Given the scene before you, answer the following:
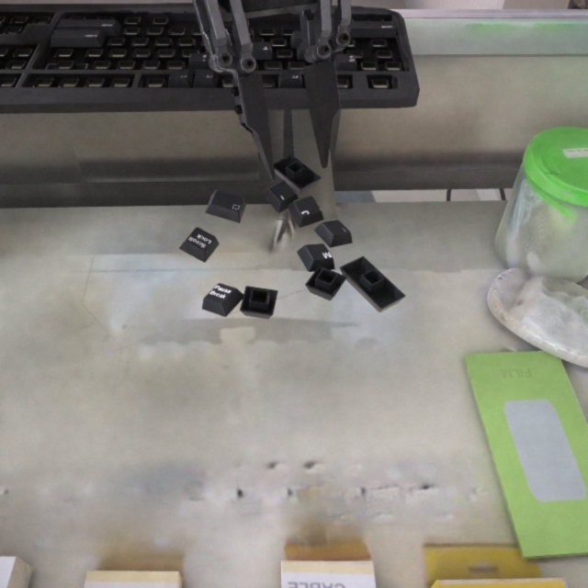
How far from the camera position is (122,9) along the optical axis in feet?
1.688

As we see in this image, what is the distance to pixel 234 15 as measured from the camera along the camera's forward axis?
30.4cm

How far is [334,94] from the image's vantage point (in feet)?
1.115

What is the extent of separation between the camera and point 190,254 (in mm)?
343

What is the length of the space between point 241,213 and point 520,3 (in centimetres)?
146.5

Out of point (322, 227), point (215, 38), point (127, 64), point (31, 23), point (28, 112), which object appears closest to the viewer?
point (215, 38)

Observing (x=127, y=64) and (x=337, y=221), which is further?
(x=127, y=64)

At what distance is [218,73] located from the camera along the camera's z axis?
0.447m

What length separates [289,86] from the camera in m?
0.437

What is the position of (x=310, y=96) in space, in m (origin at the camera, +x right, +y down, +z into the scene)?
(0.010, -0.118, 0.349)

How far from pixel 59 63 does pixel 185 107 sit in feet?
0.392

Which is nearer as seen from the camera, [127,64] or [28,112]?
[28,112]

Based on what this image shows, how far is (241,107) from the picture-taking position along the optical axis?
1.093 feet

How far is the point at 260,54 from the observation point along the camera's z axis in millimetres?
464

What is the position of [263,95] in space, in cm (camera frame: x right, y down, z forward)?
(-1.7, -11.1, 32.7)

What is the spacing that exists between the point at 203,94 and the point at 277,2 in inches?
4.97

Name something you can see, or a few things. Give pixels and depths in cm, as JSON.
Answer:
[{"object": "small black keycap", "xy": [258, 300], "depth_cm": 32.0}, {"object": "wide black keycap", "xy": [368, 284], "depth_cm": 32.1}, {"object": "black pause keycap", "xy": [216, 299], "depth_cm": 31.3}]

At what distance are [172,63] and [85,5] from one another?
0.423 feet
